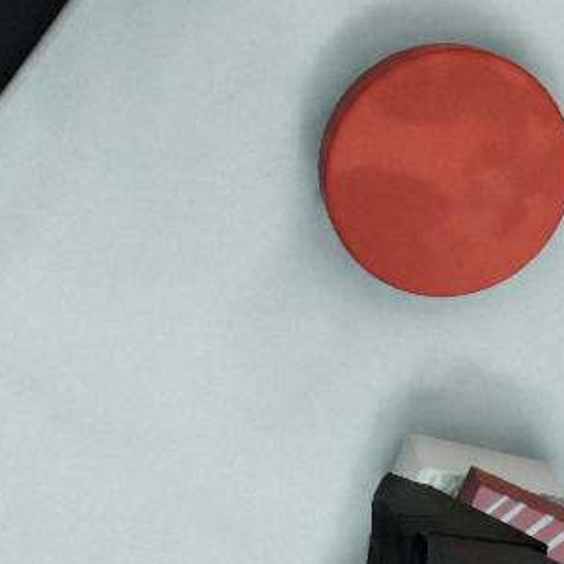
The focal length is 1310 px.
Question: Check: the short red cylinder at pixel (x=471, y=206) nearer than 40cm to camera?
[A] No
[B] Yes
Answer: B

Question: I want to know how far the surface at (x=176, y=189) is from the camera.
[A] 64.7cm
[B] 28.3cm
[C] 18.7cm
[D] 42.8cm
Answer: B

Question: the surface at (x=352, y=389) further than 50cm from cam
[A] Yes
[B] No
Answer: B

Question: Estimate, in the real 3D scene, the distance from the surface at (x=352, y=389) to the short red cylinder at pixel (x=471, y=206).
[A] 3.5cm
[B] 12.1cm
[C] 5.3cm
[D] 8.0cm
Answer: C

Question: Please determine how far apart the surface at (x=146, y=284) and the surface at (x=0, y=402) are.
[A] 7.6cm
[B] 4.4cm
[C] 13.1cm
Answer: B

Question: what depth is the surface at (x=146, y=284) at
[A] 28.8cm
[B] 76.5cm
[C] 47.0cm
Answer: A

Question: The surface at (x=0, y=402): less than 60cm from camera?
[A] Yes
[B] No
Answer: A

